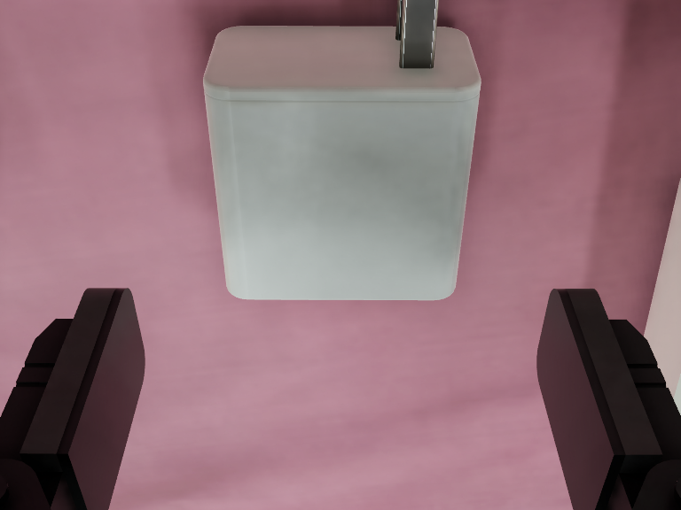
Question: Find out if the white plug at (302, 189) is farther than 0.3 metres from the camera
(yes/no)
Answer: No.

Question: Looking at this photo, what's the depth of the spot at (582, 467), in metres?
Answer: Roughly 0.120 metres from the viewpoint.

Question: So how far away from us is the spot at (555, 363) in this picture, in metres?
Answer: Somewhere near 0.134 metres.

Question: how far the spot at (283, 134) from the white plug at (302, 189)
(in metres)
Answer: 0.013 metres or so.

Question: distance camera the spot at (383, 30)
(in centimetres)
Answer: Close to 15.7 centimetres.

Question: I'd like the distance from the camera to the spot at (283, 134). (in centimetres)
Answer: 14.3 centimetres, roughly.

